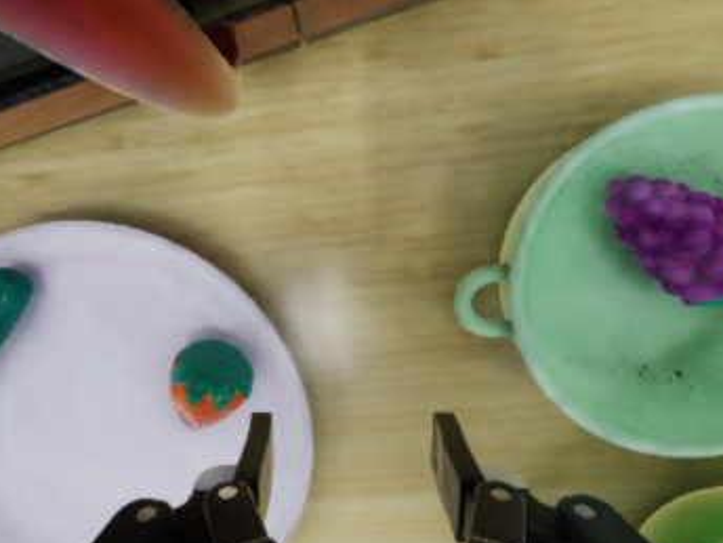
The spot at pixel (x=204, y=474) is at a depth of 131 mm.
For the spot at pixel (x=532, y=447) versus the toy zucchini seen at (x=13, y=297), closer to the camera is the toy zucchini seen at (x=13, y=297).
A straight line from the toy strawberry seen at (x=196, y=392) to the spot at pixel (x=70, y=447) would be 121 mm long.
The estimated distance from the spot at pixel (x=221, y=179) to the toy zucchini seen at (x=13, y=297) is 130 mm.
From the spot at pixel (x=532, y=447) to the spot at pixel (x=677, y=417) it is 73 mm.
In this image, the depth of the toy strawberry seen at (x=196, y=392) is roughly 224 mm.
